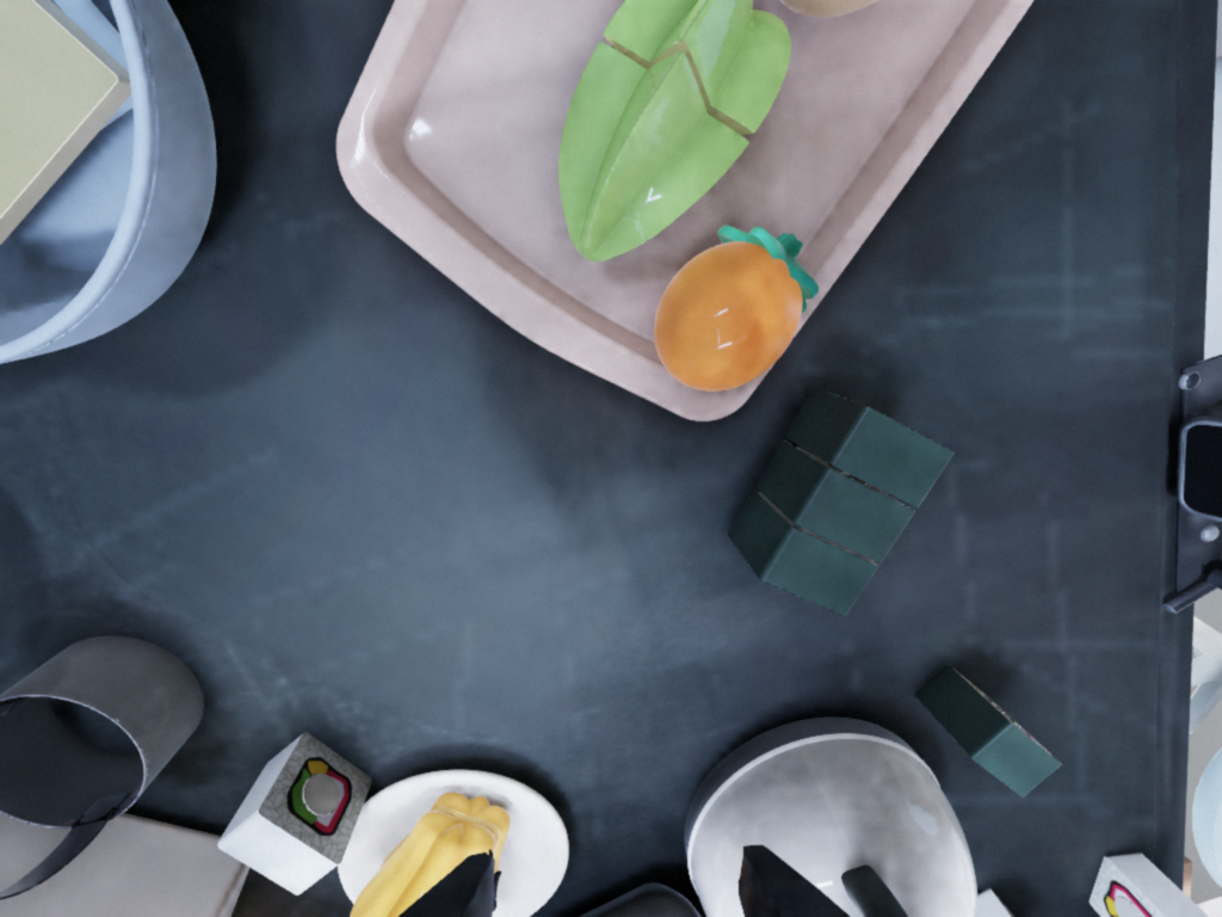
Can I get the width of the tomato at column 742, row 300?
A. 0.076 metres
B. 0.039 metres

B.

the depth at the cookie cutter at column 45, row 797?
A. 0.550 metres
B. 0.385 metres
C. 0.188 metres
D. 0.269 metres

C.

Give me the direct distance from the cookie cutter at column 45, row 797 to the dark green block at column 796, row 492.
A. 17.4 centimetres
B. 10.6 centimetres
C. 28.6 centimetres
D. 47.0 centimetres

C.

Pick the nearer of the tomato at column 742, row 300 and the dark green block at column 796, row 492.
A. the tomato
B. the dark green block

A.

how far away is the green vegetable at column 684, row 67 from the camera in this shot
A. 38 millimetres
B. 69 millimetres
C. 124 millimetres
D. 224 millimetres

C.

